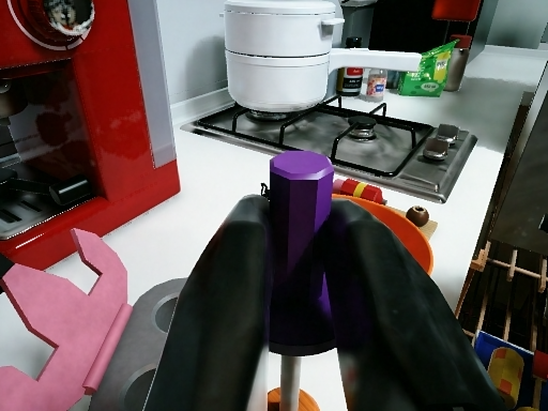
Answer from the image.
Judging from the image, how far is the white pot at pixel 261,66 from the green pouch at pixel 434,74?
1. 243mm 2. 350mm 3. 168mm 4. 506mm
4

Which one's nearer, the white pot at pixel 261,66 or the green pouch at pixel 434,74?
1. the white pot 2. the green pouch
1

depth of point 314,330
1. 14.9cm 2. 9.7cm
2

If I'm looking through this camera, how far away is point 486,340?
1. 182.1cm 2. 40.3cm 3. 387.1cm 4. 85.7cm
2

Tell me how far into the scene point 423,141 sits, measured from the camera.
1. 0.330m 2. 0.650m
2

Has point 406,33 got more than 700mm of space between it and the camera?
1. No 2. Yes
2

